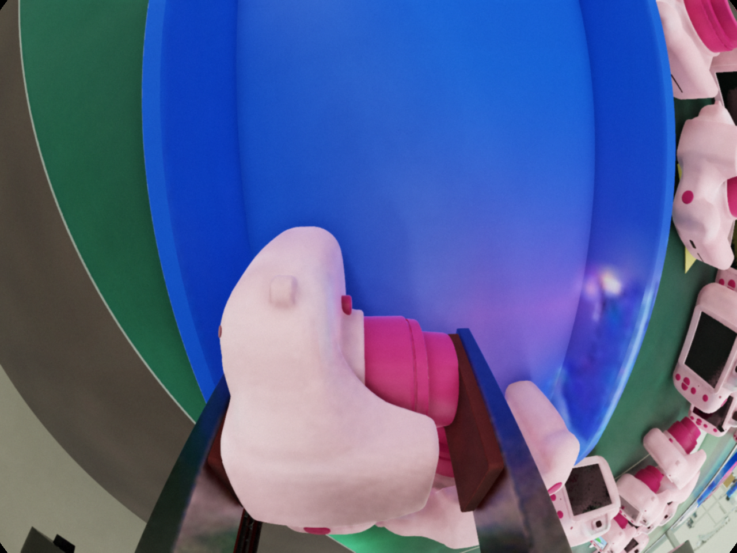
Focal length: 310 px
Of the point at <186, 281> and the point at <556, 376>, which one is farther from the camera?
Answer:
The point at <556, 376>
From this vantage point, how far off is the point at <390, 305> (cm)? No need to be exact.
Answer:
11 centimetres
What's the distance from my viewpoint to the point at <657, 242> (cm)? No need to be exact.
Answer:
8 centimetres
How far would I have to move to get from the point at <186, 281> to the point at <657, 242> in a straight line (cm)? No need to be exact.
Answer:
15 centimetres
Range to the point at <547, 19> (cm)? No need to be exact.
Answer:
8 centimetres
